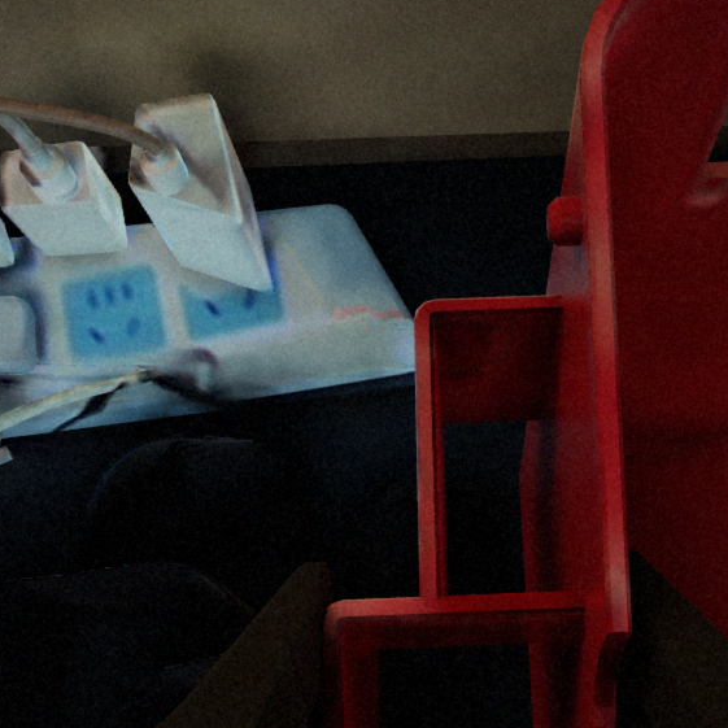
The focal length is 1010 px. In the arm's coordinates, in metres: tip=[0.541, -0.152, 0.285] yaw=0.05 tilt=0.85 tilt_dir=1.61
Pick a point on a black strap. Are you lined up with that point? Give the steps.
Black strap: at (16, 613)
Going straight down, the gripper lands at: (461, 663)
Offset right in the image ≈ -0.147 m
Offset up in the image ≈ 0.021 m
Image right, in the arm's axes = (cos(yaw), sin(yaw)) = (cos(0.05), sin(0.05)) = (0.999, 0.050)
Image up, in the arm's axes = (-sin(yaw), cos(yaw)) = (-0.050, 0.999)
Move = offset right × image right + offset up × image up = -0.147 × (0.999, 0.050) + 0.021 × (-0.050, 0.999) = (-0.148, 0.014) m
New position = tip + move = (0.541, -0.152) + (-0.148, 0.014) = (0.393, -0.138) m
Distance to move = √((-0.148)² + 0.014²) = 0.149 m
Lined up (within 0.02 m)? 0.149 ≥ 0.02, so no
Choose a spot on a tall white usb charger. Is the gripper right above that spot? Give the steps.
Tall white usb charger: at (168, 184)
Going straight down, the gripper lands at: (461, 663)
Offset right in the image ≈ -0.083 m
Offset up in the image ≈ 0.138 m
Image right, in the arm's axes = (cos(yaw), sin(yaw)) = (cos(0.05), sin(0.05)) = (0.999, 0.050)
Image up, in the arm's axes = (-sin(yaw), cos(yaw)) = (-0.050, 0.999)
Move = offset right × image right + offset up × image up = -0.083 × (0.999, 0.050) + 0.138 × (-0.050, 0.999) = (-0.090, 0.134) m
New position = tip + move = (0.541, -0.152) + (-0.090, 0.134) = (0.451, -0.018) m
Distance to move = √((-0.090)² + 0.134²) = 0.161 m
Lined up (within 0.02 m)? 0.161 ≥ 0.02, so no
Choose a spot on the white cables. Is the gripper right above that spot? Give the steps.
White cables: at (62, 400)
Going straight down, the gripper lands at: (461, 663)
Offset right in the image ≈ -0.131 m
Offset up in the image ≈ 0.089 m
Image right, in the arm's axes = (cos(yaw), sin(yaw)) = (cos(0.05), sin(0.05)) = (0.999, 0.050)
Image up, in the arm's axes = (-sin(yaw), cos(yaw)) = (-0.050, 0.999)
Move = offset right × image right + offset up × image up = -0.131 × (0.999, 0.050) + 0.089 × (-0.050, 0.999) = (-0.135, 0.082) m
New position = tip + move = (0.541, -0.152) + (-0.135, 0.082) = (0.406, -0.070) m
Distance to move = √((-0.135)² + 0.082²) = 0.158 m
Lined up (within 0.02 m)? 0.158 ≥ 0.02, so no
